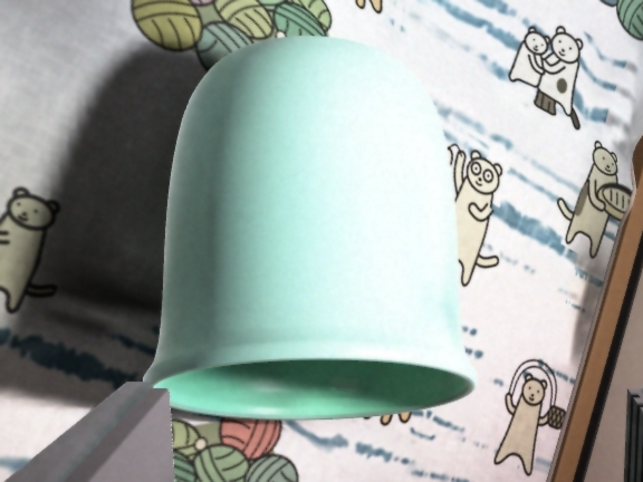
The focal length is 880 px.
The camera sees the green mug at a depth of 8.0 inches.
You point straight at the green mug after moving 0.9 inches left and 1.2 inches up.
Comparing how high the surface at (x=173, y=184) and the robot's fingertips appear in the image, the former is higher.
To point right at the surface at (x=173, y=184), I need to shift 2.4 inches left and 1.3 inches up.
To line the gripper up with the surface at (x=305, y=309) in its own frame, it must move 0.3 inches up.
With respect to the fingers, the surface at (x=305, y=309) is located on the left.
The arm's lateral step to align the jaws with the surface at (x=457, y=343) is 0.5 inches right.
